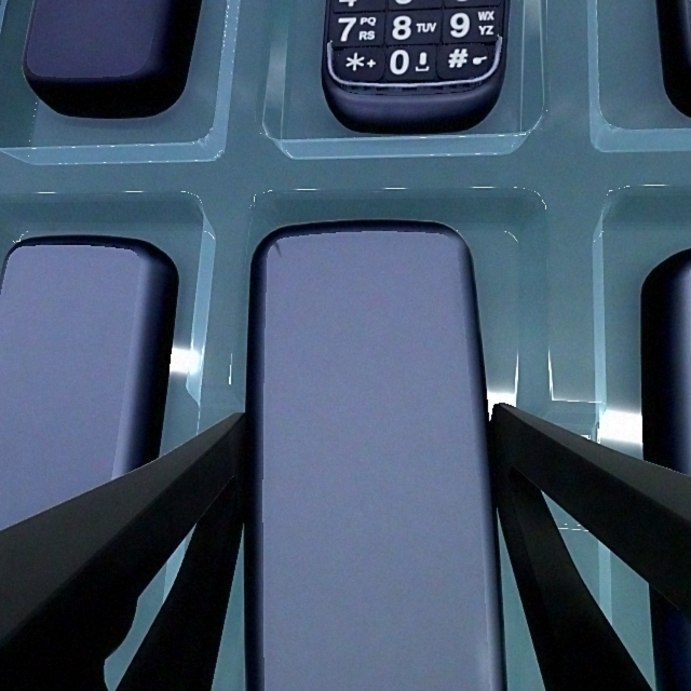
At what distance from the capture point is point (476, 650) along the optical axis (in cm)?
9.3

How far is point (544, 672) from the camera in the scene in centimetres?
8.0

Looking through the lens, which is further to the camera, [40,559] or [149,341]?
[149,341]

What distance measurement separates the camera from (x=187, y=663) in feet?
0.25

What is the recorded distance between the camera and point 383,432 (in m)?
0.10

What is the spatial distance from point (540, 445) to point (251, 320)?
2.49 inches

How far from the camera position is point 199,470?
2.90 inches

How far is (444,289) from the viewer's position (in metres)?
0.10

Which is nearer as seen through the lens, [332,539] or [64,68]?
[332,539]

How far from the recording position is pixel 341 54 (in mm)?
137

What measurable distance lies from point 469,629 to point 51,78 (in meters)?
0.19

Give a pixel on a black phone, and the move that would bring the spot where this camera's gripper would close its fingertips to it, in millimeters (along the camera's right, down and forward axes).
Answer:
(410, 447), offset (8, 2, -8)

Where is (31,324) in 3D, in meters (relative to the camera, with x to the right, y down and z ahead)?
(-0.089, -0.006, 0.137)

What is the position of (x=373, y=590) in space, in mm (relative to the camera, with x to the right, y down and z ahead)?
(5, 48, 95)

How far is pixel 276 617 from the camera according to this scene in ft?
0.31

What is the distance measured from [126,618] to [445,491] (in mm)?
96

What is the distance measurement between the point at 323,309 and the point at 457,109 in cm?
7.2

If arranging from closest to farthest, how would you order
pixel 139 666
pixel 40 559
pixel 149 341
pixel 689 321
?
pixel 40 559, pixel 139 666, pixel 689 321, pixel 149 341
